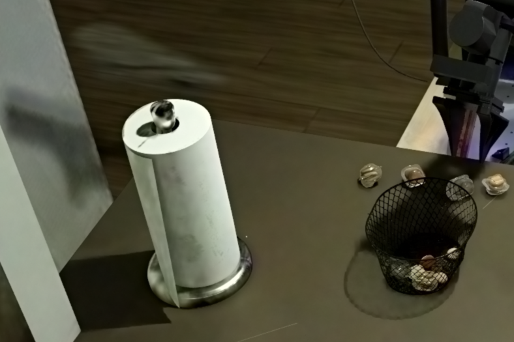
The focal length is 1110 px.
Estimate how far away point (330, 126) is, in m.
3.69
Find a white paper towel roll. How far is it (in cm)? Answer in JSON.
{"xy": [184, 174], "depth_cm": 167.5}
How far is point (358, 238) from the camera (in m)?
1.93
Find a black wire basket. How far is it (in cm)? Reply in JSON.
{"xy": [402, 247], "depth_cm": 189.5}
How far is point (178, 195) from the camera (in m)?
1.70
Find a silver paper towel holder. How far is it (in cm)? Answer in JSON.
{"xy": [245, 270], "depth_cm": 187.0}
